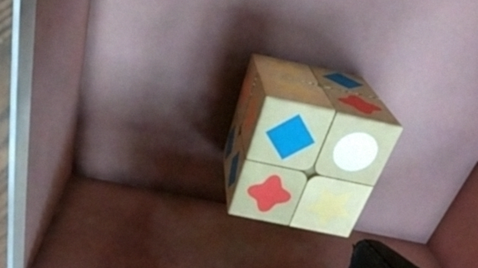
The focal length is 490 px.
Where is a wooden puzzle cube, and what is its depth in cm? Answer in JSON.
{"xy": [305, 117], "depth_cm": 16.6}
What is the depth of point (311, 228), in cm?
19.0
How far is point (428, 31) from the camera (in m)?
0.20
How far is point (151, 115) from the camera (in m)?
0.22
